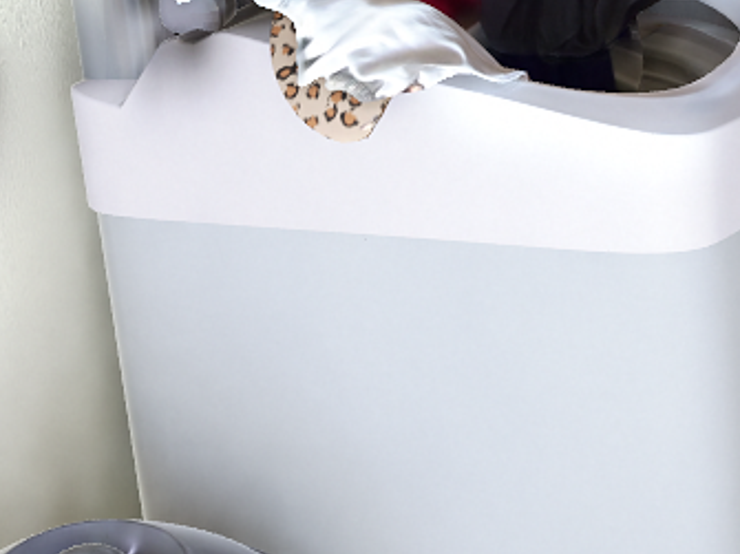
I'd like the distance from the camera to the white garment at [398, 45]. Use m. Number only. 2.85
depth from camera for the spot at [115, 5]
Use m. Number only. 3.02
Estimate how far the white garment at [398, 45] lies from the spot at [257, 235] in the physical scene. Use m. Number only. 0.29
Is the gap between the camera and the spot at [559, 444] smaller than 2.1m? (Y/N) N.
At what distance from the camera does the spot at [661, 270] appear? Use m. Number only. 2.89
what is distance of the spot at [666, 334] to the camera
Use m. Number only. 2.92
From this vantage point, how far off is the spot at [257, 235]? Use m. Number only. 3.04
